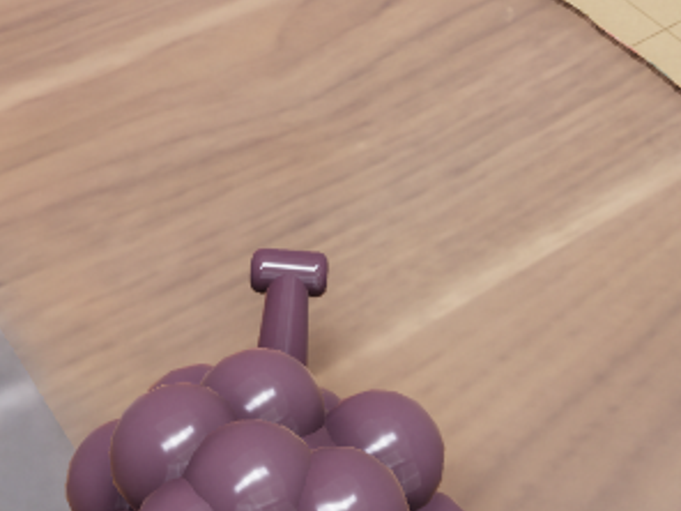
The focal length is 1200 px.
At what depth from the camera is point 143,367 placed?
243 mm

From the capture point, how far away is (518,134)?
0.29 m

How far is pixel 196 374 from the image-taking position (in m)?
0.19

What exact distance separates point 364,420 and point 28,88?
151 millimetres

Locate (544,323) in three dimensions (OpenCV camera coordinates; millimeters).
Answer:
(43, 14, 255)

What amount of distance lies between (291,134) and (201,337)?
0.205 ft

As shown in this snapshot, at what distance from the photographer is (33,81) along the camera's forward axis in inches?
11.55

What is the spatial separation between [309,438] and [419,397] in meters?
0.06

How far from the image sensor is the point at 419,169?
0.28 meters

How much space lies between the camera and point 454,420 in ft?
0.78

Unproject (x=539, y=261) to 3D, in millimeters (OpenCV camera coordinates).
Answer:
(44, 1, 266)

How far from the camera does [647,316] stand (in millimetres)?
258

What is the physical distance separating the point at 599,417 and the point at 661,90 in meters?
0.10

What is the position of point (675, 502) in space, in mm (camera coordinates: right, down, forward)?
(64, 47, 230)

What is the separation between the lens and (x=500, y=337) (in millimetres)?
252

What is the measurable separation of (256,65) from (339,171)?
0.136 ft

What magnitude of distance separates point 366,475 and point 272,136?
0.441 ft

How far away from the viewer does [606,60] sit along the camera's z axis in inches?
12.21
